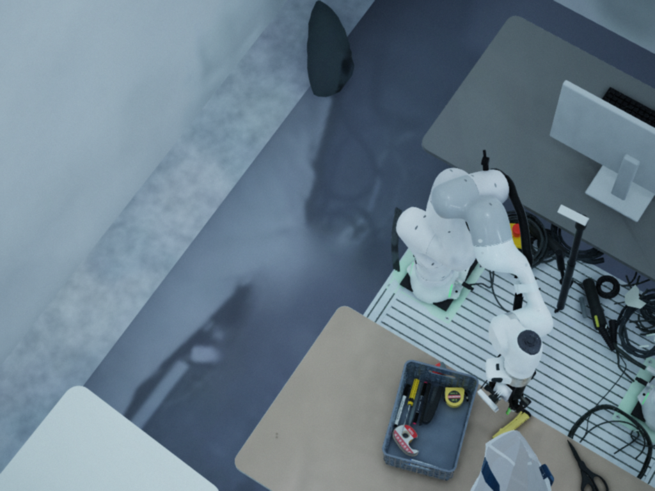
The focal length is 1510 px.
> Less than 7 feet between the lens and pixel column 171, row 10?
no
> does the camera sit more than 23 feet from the black scissors seen at column 585, row 475
no
> Tell me how far into the scene pixel column 263, row 122 sits, measured from the camera. Measure in feet. Round it.
19 feet
> Length of the straight line joining pixel column 67, row 353 and the black scissors seen at column 585, row 475? Measure in feet. Round it.
7 feet
